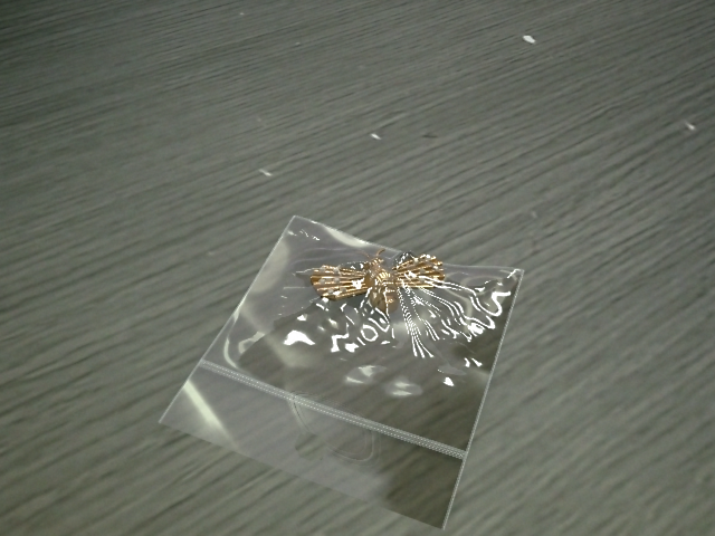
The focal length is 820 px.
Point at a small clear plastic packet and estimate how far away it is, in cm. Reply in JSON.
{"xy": [356, 376], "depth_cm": 16.7}
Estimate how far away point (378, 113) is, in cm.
23.9
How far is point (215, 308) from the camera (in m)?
0.18
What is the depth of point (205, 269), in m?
0.19
